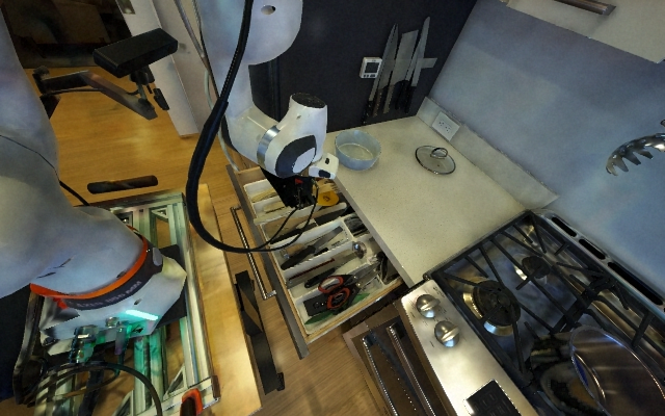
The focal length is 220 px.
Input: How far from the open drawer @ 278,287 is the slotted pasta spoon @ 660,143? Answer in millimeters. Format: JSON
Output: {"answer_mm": 810}
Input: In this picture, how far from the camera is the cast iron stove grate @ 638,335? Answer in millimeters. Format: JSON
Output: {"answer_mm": 563}
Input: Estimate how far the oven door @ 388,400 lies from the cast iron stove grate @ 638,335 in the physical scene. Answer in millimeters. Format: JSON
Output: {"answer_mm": 730}
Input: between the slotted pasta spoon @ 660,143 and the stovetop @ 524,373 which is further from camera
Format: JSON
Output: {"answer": "stovetop"}
